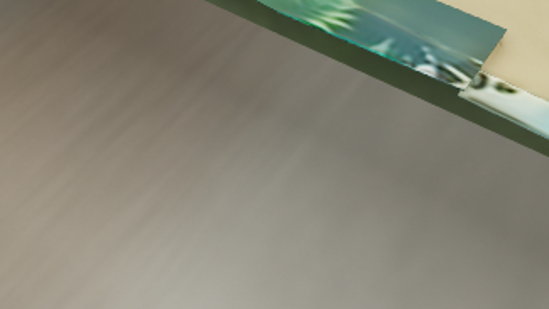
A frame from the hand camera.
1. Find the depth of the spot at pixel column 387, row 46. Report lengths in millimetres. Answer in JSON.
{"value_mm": 325}
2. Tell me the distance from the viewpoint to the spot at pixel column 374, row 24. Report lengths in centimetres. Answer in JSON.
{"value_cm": 33.4}
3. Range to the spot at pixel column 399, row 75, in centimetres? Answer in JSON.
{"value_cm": 37.4}
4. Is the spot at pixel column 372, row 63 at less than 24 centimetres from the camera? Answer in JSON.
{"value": false}
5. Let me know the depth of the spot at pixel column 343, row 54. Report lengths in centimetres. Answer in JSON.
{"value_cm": 38.7}
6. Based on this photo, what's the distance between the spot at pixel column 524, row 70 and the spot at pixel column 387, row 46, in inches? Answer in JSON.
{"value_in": 1.8}
